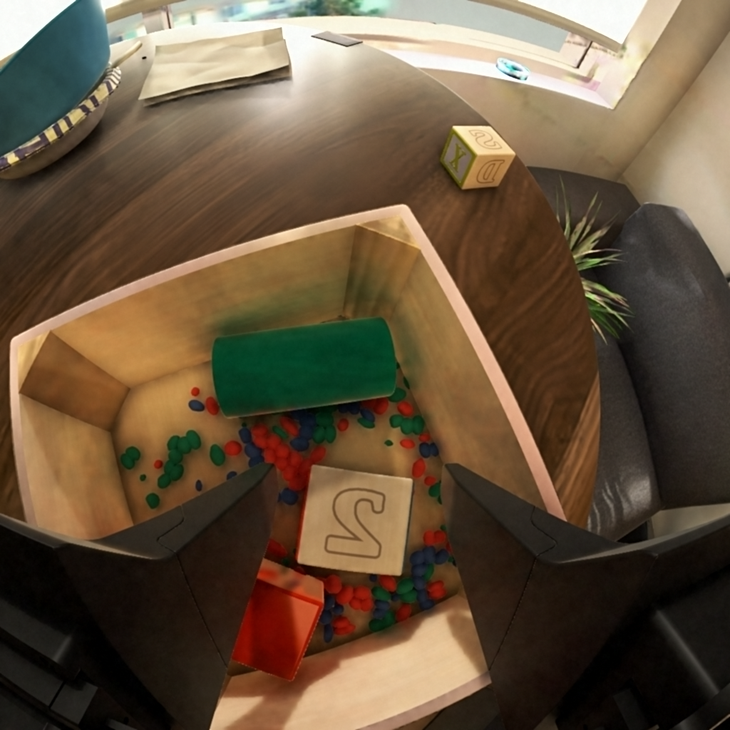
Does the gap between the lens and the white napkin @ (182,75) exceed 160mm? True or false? True
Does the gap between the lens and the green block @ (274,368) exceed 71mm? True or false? True
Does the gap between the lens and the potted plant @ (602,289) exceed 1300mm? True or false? False
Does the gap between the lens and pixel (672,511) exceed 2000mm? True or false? False
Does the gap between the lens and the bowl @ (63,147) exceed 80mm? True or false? True
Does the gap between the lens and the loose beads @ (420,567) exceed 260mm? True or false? False
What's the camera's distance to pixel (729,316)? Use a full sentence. The estimated depth of pixel (729,316) from the camera is 629mm.
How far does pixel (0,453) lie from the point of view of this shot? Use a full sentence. The range from the camera to pixel (0,453) is 111mm.
